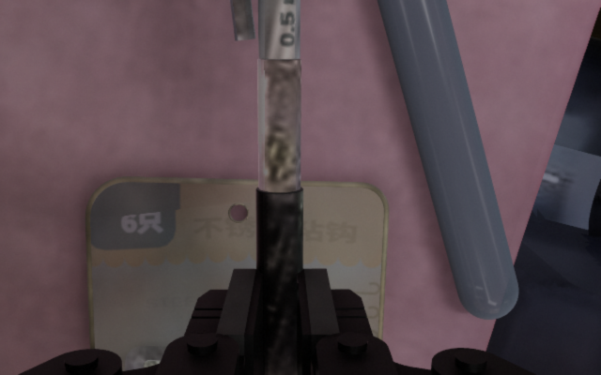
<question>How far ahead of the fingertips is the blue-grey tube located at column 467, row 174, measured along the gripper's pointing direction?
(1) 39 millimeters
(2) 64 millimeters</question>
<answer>2</answer>
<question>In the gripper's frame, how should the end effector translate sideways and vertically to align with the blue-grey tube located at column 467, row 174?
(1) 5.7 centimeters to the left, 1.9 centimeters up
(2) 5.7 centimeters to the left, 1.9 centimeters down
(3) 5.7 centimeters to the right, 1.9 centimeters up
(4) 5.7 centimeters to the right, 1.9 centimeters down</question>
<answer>3</answer>
